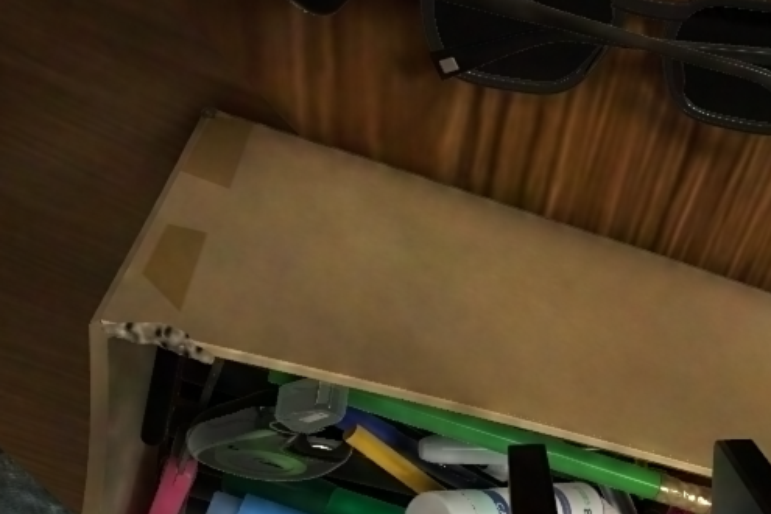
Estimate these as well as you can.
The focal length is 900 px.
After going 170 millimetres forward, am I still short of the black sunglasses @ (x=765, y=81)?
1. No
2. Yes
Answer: 1
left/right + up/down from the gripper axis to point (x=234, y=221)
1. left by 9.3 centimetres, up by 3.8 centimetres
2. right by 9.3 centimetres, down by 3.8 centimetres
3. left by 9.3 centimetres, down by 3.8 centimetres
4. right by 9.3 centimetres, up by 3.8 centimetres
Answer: 1
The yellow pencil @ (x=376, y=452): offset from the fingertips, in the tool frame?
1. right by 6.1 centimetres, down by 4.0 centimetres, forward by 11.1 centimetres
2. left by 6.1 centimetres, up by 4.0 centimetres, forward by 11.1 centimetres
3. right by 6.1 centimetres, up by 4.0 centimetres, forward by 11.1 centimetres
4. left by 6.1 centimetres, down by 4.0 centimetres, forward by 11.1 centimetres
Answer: 4
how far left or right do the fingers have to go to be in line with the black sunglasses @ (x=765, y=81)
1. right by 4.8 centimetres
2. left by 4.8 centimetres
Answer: 1
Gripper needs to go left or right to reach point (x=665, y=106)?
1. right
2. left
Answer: 1
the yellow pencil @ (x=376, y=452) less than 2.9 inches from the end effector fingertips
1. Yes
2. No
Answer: 2
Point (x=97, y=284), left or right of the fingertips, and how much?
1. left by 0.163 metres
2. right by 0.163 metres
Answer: 1
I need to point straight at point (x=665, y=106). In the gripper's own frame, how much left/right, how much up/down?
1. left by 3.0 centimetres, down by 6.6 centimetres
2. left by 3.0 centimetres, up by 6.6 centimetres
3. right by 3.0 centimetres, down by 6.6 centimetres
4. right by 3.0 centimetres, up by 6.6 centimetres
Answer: 4
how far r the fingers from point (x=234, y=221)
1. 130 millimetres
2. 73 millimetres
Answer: 1
